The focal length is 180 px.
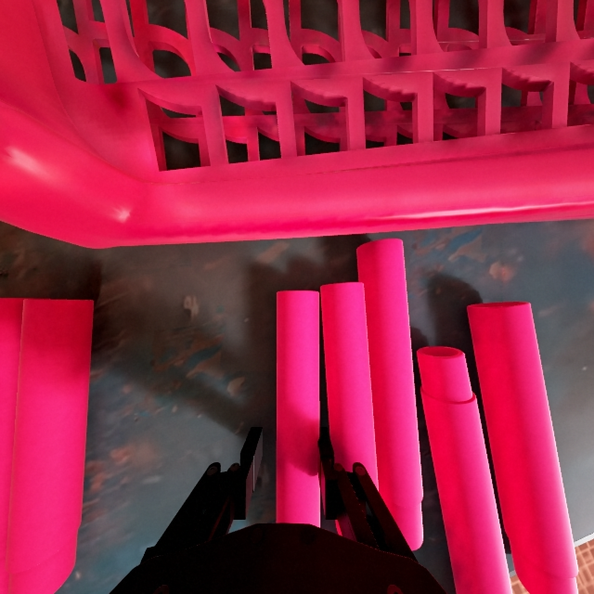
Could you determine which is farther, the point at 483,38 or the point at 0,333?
the point at 0,333

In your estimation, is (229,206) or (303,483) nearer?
(229,206)

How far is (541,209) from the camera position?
0.077m

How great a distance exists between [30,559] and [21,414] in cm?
7.7

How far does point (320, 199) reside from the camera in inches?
2.88

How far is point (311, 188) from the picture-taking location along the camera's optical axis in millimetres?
73

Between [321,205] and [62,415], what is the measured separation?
18.2 cm

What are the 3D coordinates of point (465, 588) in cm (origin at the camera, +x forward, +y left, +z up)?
(9.9, -9.5, -16.4)

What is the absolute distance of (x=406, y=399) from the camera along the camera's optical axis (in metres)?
0.094

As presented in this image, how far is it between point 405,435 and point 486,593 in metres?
0.092

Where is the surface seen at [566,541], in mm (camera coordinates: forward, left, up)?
(92, -140, -127)

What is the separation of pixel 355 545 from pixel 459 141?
149 mm

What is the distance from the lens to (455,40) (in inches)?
4.22

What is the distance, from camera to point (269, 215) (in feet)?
0.238

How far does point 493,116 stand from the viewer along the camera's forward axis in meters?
0.076

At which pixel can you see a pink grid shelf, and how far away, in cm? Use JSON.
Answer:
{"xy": [93, 187], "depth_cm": 6.0}

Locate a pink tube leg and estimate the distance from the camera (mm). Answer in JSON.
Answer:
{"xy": [543, 562], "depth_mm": 95}

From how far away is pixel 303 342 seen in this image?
95 mm
